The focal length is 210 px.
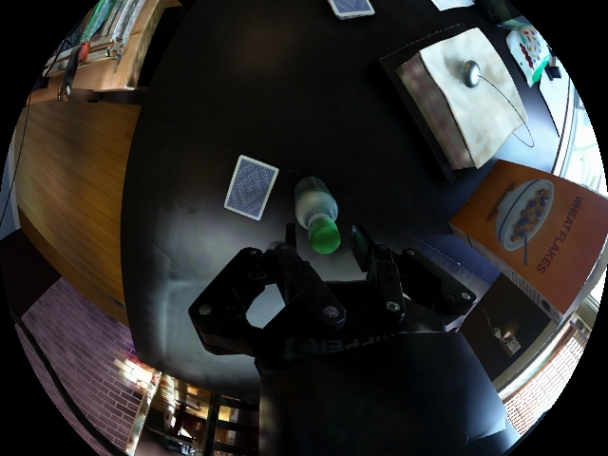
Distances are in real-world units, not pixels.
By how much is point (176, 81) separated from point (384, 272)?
0.373 m

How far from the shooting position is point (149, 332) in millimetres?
461

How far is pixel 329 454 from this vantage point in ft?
0.069

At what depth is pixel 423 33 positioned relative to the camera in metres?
0.206

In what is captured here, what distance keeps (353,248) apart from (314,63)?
265 mm

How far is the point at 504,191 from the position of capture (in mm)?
254

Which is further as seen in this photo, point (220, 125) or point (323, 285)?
point (220, 125)

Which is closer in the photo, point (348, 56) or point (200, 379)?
point (348, 56)

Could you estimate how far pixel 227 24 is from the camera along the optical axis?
199 millimetres

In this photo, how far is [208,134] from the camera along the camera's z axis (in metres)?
0.274

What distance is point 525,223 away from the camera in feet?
0.634

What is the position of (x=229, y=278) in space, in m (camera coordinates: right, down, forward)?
(-0.035, 0.024, 0.093)

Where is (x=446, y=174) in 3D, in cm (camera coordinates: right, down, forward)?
(22.1, -8.3, 26.9)

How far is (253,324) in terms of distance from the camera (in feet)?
1.427

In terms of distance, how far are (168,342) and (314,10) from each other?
84.4cm

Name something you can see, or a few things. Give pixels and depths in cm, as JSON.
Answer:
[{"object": "single playing card", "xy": [254, 190], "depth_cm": 31.2}, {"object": "black slab", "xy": [421, 131], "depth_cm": 25.0}, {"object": "orange box", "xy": [524, 225], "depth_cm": 19.4}, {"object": "chair", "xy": [209, 430], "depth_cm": 59.1}]

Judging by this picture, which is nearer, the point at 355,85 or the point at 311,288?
the point at 311,288

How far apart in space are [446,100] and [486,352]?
117.7 cm
